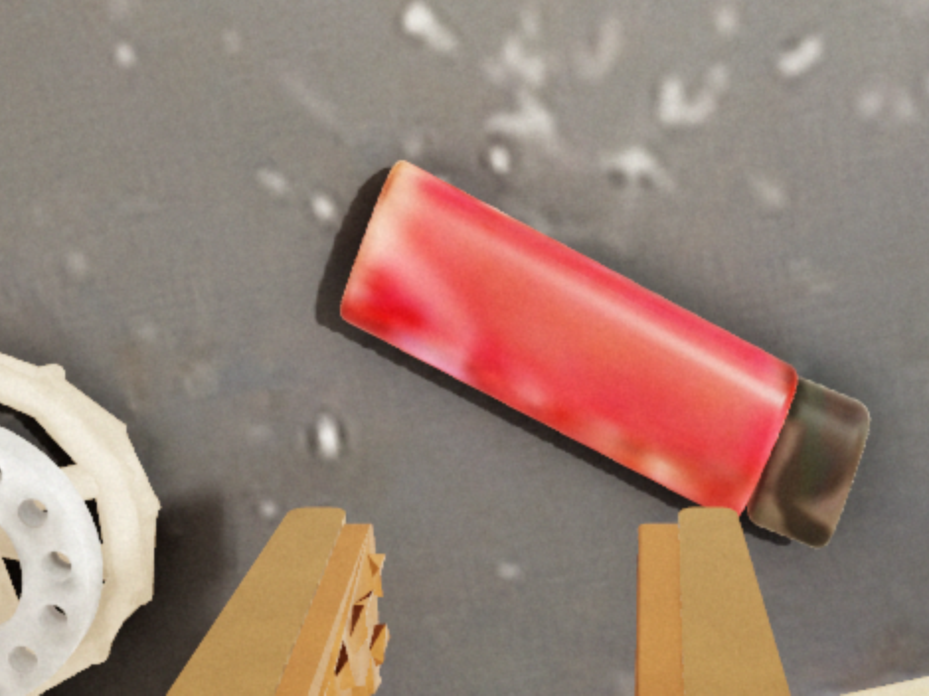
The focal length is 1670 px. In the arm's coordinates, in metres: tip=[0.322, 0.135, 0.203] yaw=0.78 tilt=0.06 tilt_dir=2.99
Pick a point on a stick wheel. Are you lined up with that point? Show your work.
Stick wheel: pixel (8, 386)
Where the gripper would land: (611, 230)
Offset right in the image ≈ -0.085 m
Offset up in the image ≈ -0.020 m
Image right, in the arm's axes = (cos(yaw), sin(yaw)) = (cos(0.78), sin(0.78)) = (0.711, 0.703)
Image up, in the arm's axes = (-sin(yaw), cos(yaw)) = (-0.703, 0.711)
Move = offset right × image right + offset up × image up = -0.085 × (0.711, 0.703) + (-0.020) × (-0.703, 0.711) = (-0.046, -0.074) m
Goal = tip + move = (0.322, 0.135) + (-0.046, -0.074) = (0.276, 0.061) m
Length of the move = √((-0.046)² + (-0.074)²) = 0.087 m
Lined up (within 0.02 m)? 0.087 ≥ 0.02, so no
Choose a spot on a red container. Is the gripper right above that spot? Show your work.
Red container: pixel (639, 360)
Where the gripper would land: (611, 230)
Offset right in the image ≈ 0.005 m
Offset up in the image ≈ -0.015 m
Image right, in the arm's axes = (cos(yaw), sin(yaw)) = (cos(0.78), sin(0.78)) = (0.711, 0.703)
Image up, in the arm's axes = (-sin(yaw), cos(yaw)) = (-0.703, 0.711)
Move = offset right × image right + offset up × image up = 0.005 × (0.711, 0.703) + (-0.015) × (-0.703, 0.711) = (0.014, -0.007) m
Goal = tip + move = (0.322, 0.135) + (0.014, -0.007) = (0.336, 0.128) m
Length of the move = √(0.014² + (-0.007)²) = 0.016 m
Lined up (within 0.02 m)? 0.016 < 0.02, so yes
